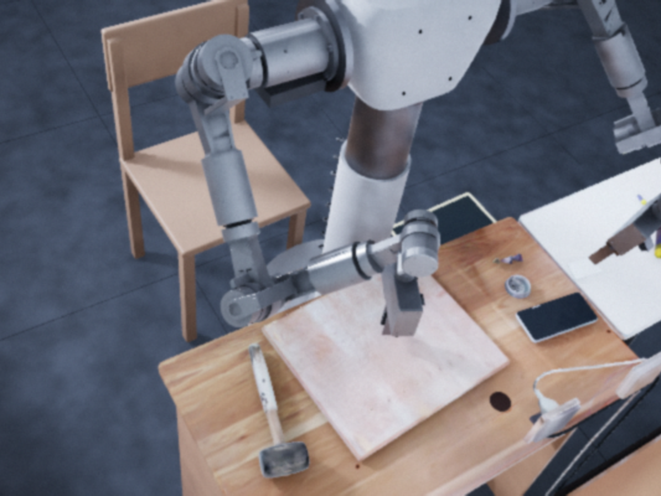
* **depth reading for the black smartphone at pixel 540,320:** 1.67m.
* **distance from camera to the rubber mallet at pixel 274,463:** 1.37m.
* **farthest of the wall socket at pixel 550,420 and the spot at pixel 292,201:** The spot at pixel 292,201.
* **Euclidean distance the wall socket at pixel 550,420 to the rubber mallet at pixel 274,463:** 0.48m.
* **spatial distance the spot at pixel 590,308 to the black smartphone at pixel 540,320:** 0.13m.
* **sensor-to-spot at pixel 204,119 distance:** 1.35m.
